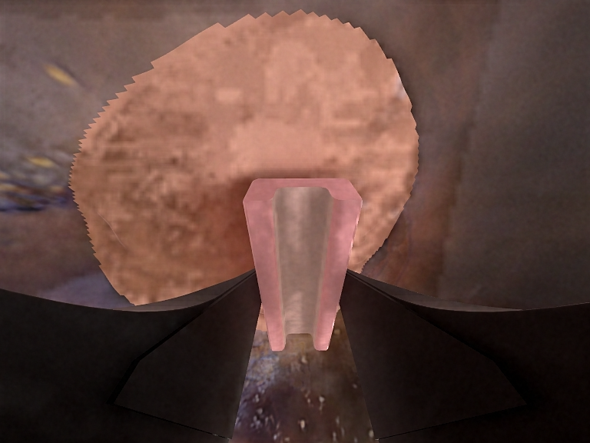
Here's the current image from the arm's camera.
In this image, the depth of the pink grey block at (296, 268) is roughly 10.4 centimetres.
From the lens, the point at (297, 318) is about 13.5 centimetres away.
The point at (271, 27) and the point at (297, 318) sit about 16.1 centimetres from each other.
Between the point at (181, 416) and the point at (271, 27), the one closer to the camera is the point at (181, 416).
